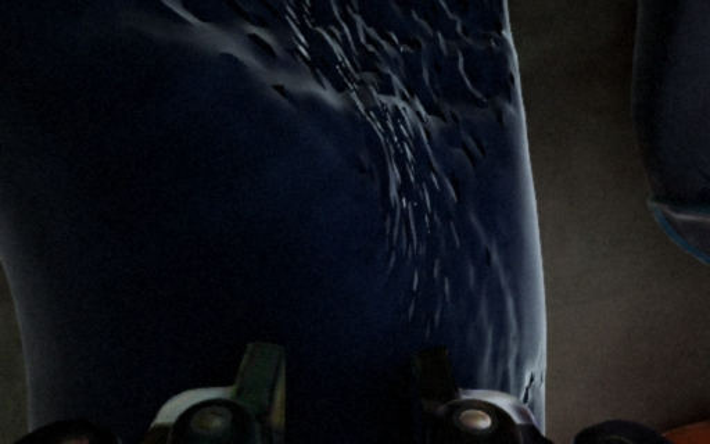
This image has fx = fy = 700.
(1) Estimate the extra distance from the camera to the point at (619,351) compared with the point at (501,274). Tell me briefly.
Solution: Estimated 187 mm.
(2) What is the direct line distance between the point at (501,274) and the point at (383,121)? Answer in a sentence.
Solution: The distance is about 40 mm.
(3) What's the camera depth reading for the point at (383,121)? Answer in a sentence.
Solution: Its depth is about 145 mm.
